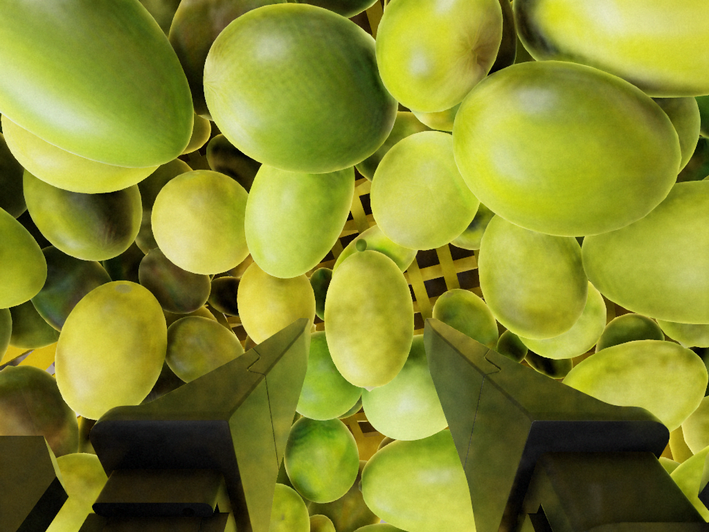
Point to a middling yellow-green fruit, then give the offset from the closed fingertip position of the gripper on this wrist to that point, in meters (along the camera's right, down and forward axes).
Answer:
[381,342], offset (0.005, 0.005, -0.009)

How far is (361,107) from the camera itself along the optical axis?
0.298 feet

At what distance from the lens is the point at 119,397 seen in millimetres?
163

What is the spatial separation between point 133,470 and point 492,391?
0.08 metres

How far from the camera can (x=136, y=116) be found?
8.7cm

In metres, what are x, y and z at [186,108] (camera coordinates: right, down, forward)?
(-0.043, -0.040, 0.096)

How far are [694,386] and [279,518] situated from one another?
0.18 metres

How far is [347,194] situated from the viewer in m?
0.15

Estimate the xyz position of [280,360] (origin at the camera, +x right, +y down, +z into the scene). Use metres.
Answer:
(-0.021, 0.026, 0.106)

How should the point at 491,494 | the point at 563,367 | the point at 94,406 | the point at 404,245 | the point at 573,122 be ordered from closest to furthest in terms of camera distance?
the point at 573,122 < the point at 491,494 < the point at 404,245 < the point at 94,406 < the point at 563,367

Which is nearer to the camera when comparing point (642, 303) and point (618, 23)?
point (618, 23)

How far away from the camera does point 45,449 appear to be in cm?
6.7

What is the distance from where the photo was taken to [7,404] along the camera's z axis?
179mm

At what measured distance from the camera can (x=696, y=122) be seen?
10.1cm

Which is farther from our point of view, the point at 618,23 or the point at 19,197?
the point at 19,197

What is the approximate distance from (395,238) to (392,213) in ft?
0.04

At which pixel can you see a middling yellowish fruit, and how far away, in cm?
[192,211], 14.1 cm

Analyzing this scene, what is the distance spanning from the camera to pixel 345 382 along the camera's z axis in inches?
6.62

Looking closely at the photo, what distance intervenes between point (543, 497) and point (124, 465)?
8.7cm
